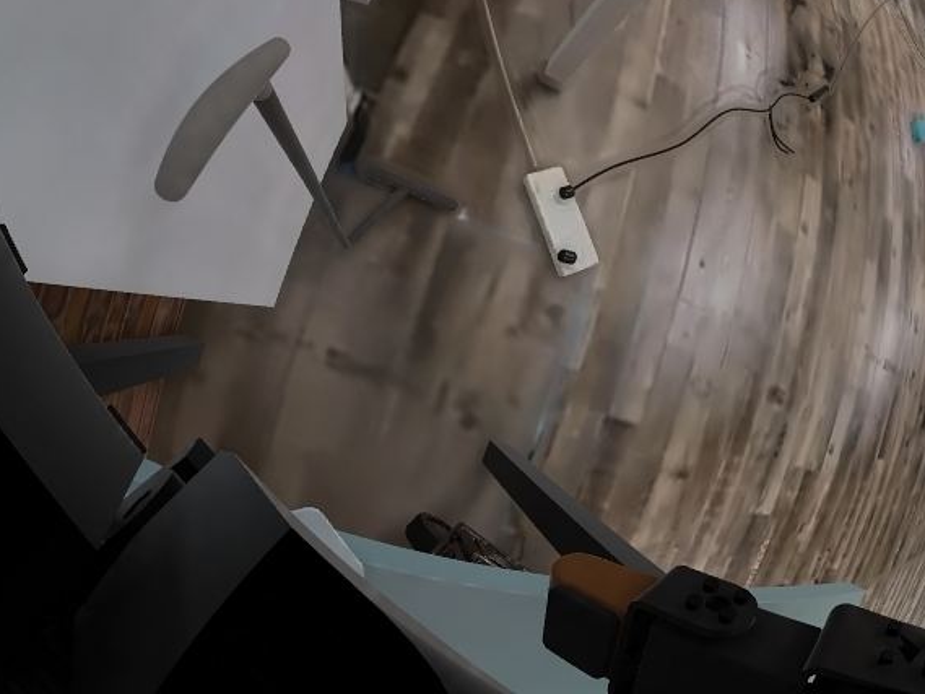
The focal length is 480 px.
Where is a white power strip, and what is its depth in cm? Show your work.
Pixel: (558, 199)
Endpoints: (543, 170), (580, 270)
Size in pixels = √((580 - 543)² + (270 - 170)²) = 107 px
Actual size ≈ 21.9 cm
Distance = focal length × actual size / size in pixels = 480 × 21.9 / 107 = 98.2 cm
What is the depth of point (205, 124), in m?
0.220
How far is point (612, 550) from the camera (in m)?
0.451
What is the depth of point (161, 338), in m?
0.703
